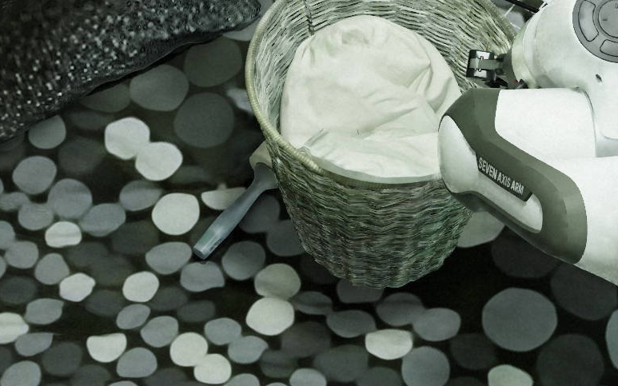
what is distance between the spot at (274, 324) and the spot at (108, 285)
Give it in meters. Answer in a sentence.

In the real scene, the spot at (274, 324) and the spot at (108, 285) are separated by 0.21 m, point to point.

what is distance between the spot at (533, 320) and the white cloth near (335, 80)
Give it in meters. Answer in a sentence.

In the real scene, the spot at (533, 320) and the white cloth near (335, 80) are separated by 0.39 m, point to point.

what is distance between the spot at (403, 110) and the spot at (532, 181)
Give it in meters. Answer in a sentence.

In the real scene, the spot at (403, 110) and the spot at (532, 181) are separated by 0.54 m, point to point.

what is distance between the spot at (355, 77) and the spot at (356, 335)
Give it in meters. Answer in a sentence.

In the real scene, the spot at (355, 77) and the spot at (356, 335) are separated by 0.32 m, point to point.

